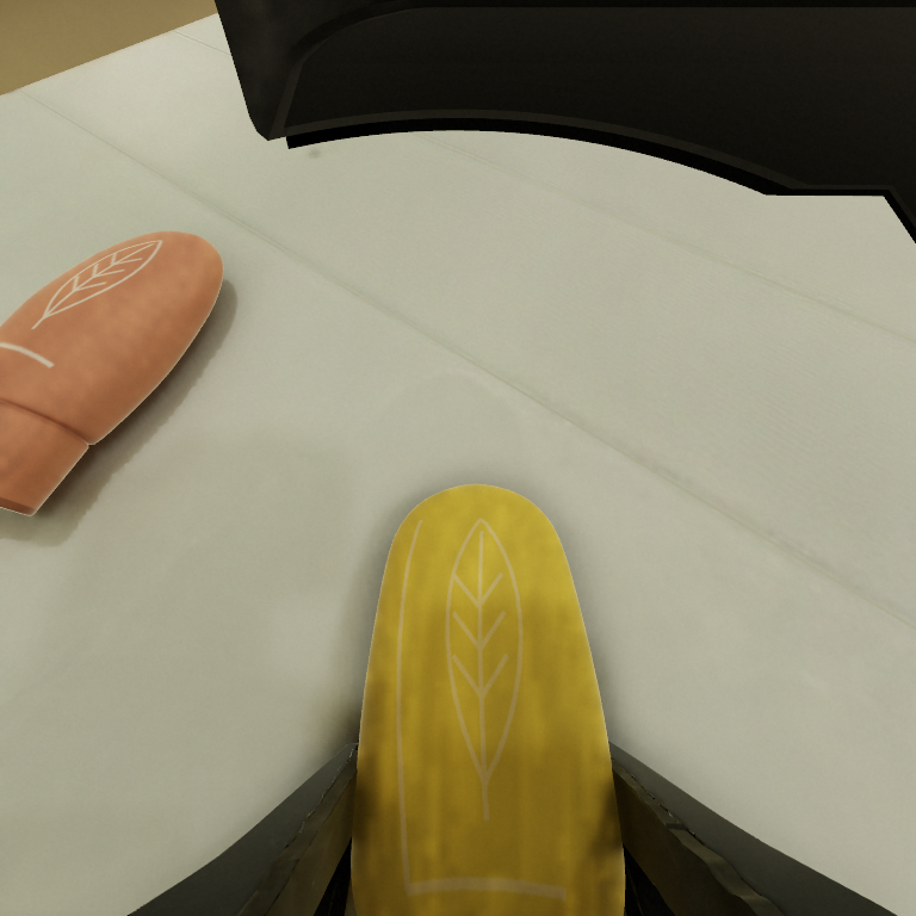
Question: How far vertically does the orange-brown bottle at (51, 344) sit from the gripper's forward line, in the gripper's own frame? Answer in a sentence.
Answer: In the eye-in-hand camera, the up/down gap between the gripper's aim and the orange-brown bottle at (51, 344) is 0.09 m up.

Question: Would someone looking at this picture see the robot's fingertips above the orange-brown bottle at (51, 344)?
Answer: No.

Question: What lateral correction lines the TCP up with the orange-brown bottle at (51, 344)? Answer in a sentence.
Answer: With respect to the gripper tips, the lateral displacement of the orange-brown bottle at (51, 344) is 0.11 m left.

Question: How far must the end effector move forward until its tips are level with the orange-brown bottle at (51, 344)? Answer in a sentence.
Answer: The axial distance from the jaws to the orange-brown bottle at (51, 344) is 0.02 m.

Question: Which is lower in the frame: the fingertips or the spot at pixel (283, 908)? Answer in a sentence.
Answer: The spot at pixel (283, 908) is lower in the frame.

